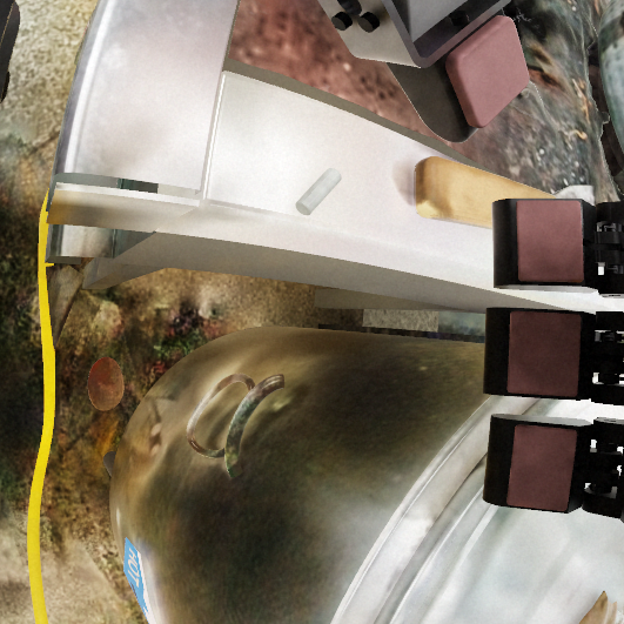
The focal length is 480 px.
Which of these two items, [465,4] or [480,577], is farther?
[480,577]

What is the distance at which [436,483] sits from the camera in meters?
0.23

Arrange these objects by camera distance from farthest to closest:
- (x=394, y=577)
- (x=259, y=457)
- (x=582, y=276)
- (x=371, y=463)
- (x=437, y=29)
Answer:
(x=259, y=457)
(x=371, y=463)
(x=394, y=577)
(x=582, y=276)
(x=437, y=29)

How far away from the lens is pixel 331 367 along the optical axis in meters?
0.42

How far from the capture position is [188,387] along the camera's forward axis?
1.797 ft

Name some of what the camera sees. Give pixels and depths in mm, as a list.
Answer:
- yellow hose (35, 591): 468 mm

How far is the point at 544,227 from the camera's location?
0.12 m

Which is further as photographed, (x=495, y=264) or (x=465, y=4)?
(x=495, y=264)

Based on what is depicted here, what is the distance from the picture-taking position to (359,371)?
0.39 metres

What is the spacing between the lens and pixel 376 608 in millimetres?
215

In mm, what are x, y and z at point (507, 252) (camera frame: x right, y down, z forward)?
(55, -19, 129)

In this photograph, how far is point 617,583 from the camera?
13.51 inches

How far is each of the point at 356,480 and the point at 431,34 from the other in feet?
0.78

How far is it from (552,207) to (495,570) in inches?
8.28

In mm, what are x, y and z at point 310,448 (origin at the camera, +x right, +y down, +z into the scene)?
(-1, 92, 316)

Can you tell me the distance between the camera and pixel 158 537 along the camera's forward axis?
15.83 inches

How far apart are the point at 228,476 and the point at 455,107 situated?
0.33 m
